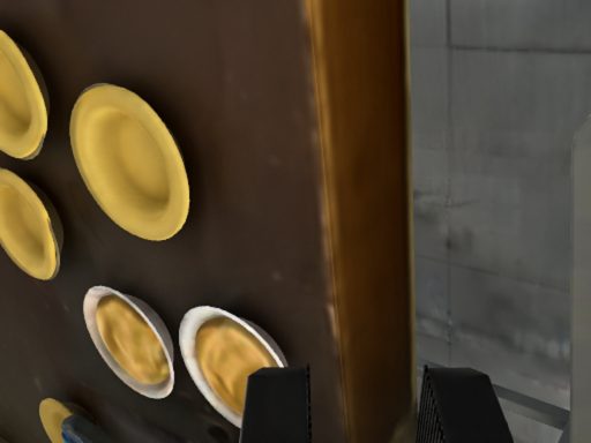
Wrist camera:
Find the distance between the pastry shell at column 31, row 250 and the camera.
Answer:
40.1 centimetres from the camera.
camera to the mold at column 147, row 351 distance pls
Answer:
I'd estimate 35.4 centimetres.
I want to know how far the spot at column 450, row 235 is from the camera.
Answer:
Around 120.0 centimetres.
